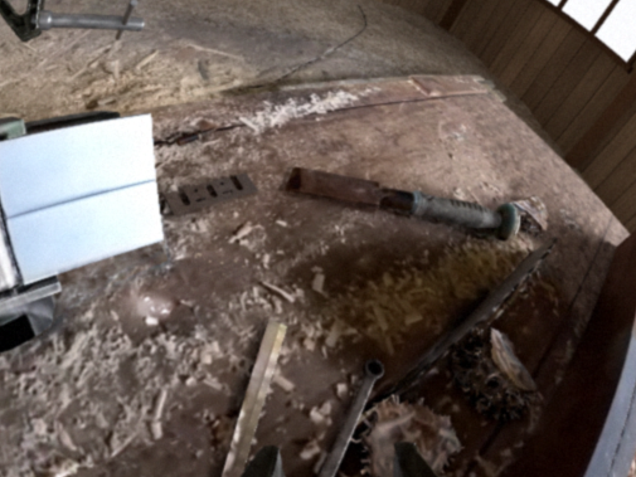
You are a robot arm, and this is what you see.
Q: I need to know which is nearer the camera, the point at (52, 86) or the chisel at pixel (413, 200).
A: the chisel at pixel (413, 200)
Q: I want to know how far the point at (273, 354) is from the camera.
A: 256 mm
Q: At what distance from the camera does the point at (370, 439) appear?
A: 236 mm
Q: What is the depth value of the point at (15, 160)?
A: 158 mm
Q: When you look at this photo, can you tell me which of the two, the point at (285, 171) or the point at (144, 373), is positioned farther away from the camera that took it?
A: the point at (285, 171)
